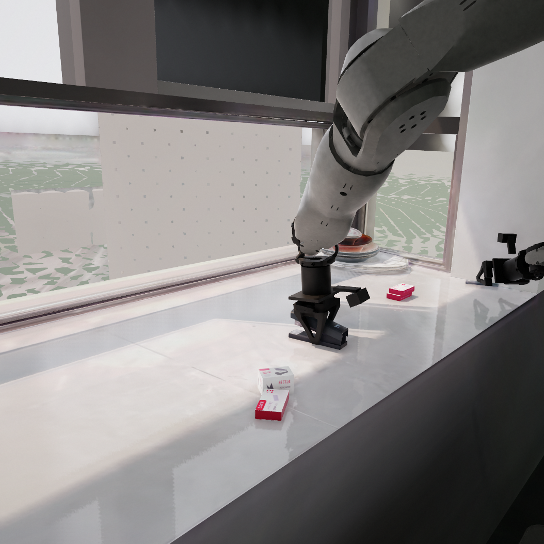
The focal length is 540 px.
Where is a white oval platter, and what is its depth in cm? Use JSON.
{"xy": [376, 264], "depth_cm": 166.6}
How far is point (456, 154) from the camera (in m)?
1.603
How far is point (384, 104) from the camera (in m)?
0.558
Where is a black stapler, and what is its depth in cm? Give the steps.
Location: (332, 332)
Edge pixels: (331, 347), (339, 324)
Apparent size = sqrt((339 - 331)**2 + (347 - 324)**2) = 24 px
True size ~ 4.8 cm
Distance = focal length * true size / apparent size = 540 * 4.8 / 24 = 108.0 cm
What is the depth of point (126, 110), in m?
1.154
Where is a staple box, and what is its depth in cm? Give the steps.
Location: (269, 397)
Edge pixels: (258, 403), (286, 405)
Apparent size = sqrt((286 - 258)**2 + (405 - 403)**2) = 28 px
True size ~ 4.2 cm
Distance = focal length * true size / apparent size = 540 * 4.2 / 28 = 81.0 cm
